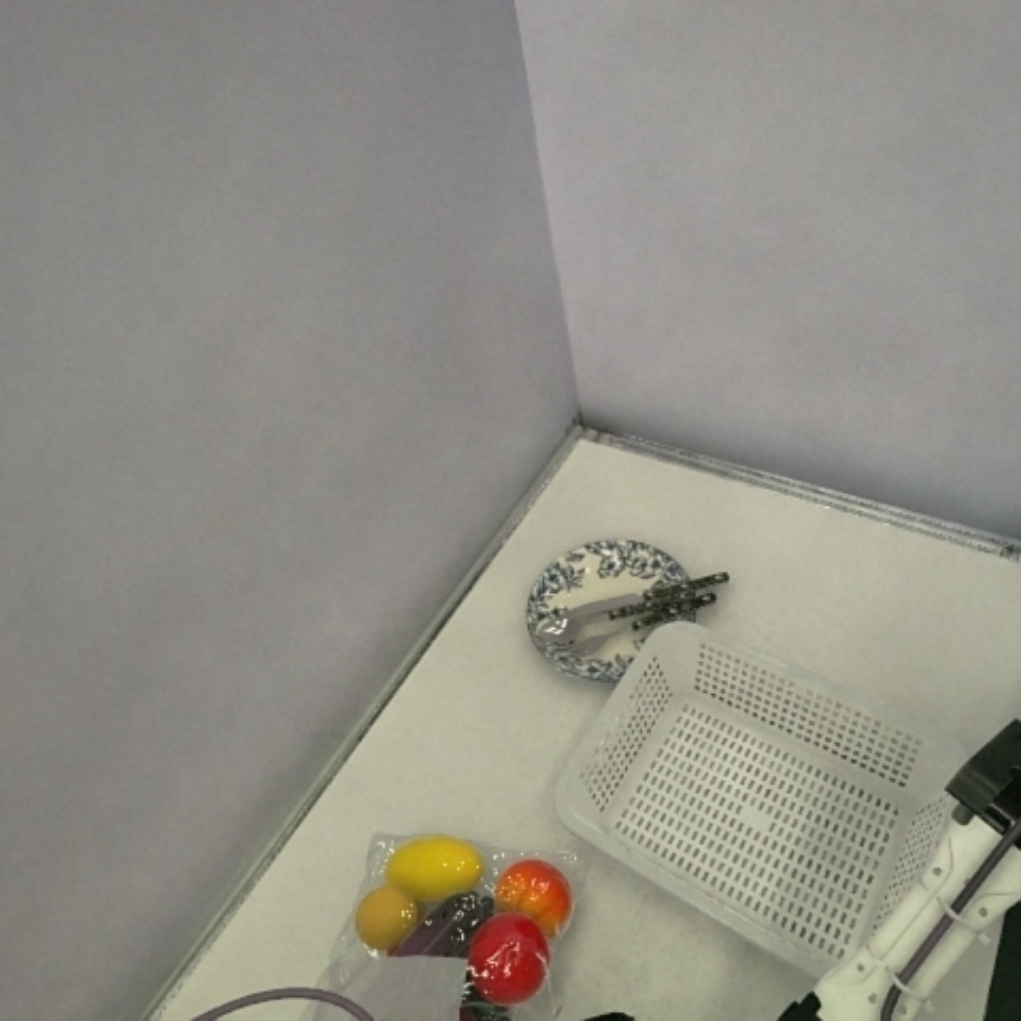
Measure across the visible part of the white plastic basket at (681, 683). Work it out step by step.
True size ≈ 27.2 cm
Edge pixels: (690, 908), (827, 678)
Apparent size = √((827 - 690)² + (908 - 678)²) = 268 px
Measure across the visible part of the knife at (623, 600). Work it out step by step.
True size ≈ 22.4 cm
Edge pixels: (559, 615), (729, 576)
Apparent size = √((729 - 559)² + (615 - 576)²) = 174 px
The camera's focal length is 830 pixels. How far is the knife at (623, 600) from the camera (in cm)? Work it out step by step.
Distance from the camera = focal length · true size / apparent size = 830 · 22.4 / 174 = 106.9 cm
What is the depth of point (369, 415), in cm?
90.4
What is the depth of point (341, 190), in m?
0.78
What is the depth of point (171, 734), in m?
0.79
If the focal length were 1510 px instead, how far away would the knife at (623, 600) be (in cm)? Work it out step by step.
Distance from the camera = focal length · true size / apparent size = 1510 · 22.4 / 174 = 194.4 cm
